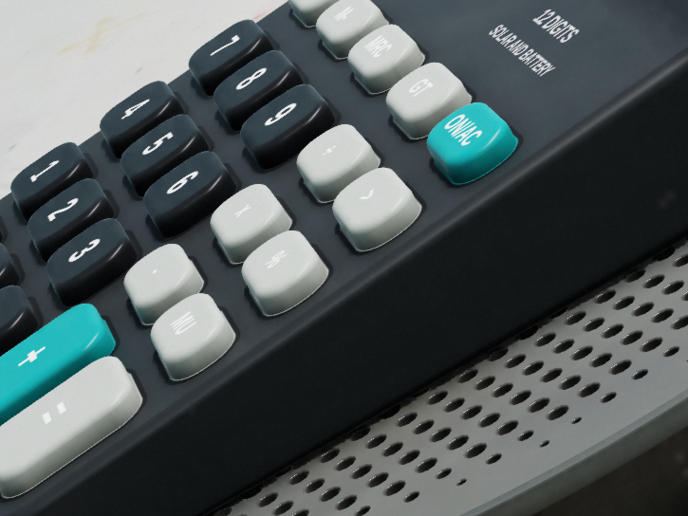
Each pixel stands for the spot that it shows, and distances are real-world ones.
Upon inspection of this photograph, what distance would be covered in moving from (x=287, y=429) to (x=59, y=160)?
0.11 metres

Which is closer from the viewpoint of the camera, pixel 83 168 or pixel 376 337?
pixel 376 337

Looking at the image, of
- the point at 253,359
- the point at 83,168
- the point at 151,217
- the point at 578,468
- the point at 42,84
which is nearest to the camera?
the point at 578,468

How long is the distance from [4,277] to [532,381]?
10.3 centimetres

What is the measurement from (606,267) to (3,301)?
9.4cm

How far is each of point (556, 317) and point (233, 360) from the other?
0.128ft

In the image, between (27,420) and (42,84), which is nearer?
(27,420)

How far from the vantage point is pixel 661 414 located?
0.36 meters

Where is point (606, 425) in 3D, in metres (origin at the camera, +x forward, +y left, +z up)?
(0.360, -0.029, -0.018)

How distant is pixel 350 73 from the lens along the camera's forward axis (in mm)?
451

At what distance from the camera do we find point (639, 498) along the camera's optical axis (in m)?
0.42

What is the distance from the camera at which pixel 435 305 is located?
388 mm

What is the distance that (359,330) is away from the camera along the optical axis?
38.7cm

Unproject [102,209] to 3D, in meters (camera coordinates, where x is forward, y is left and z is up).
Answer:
(0.456, 0.034, 0.007)

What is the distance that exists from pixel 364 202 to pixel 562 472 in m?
0.05

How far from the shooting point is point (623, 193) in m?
0.39

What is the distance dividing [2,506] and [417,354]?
0.172 ft

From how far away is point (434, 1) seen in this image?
456 mm

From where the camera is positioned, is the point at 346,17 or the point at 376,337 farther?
the point at 346,17

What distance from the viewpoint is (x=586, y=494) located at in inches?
16.61

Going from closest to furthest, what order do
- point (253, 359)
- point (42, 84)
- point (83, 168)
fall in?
point (253, 359) → point (83, 168) → point (42, 84)

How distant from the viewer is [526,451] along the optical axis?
36.4 centimetres

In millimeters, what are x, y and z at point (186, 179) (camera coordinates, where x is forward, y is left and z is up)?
(442, 21, 11)
